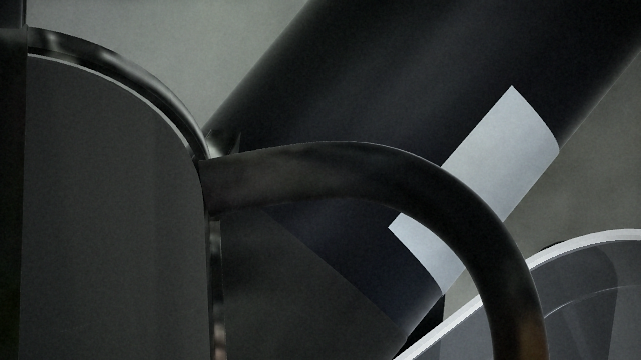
Prompt: What's the camera's distance to the surface at column 324, row 10?
A: 56.1 cm
B: 29.9 cm
Response: A

Prompt: Work out how far the surface at column 366, row 165 is from the camera's viewpoint.
A: 30.0 cm
B: 18.3 cm
C: 49.2 cm
Response: C

Prompt: Next: the surface at column 197, row 167 or the surface at column 6, row 342, which is closer to the camera?
A: the surface at column 6, row 342
B: the surface at column 197, row 167
Response: A

